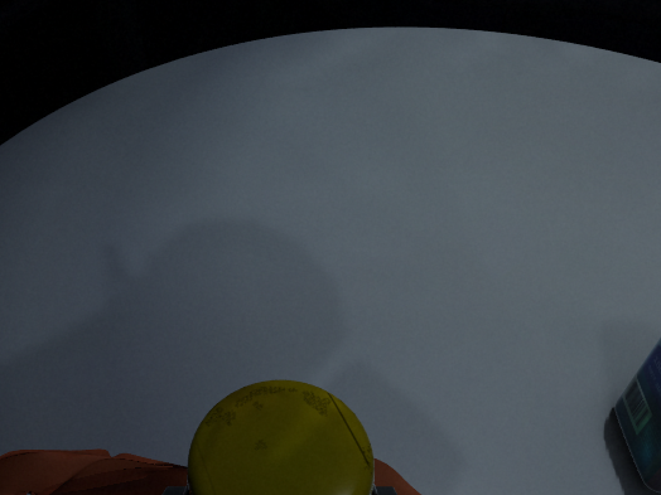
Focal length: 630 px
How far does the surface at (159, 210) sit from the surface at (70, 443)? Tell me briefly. Taking depth into account, the surface at (70, 443) and the surface at (159, 210) are 20.1cm apart.
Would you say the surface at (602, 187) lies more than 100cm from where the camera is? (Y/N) N
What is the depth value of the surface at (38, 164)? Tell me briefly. The surface at (38, 164) is at a depth of 51.6cm.
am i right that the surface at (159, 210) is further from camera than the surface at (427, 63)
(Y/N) N
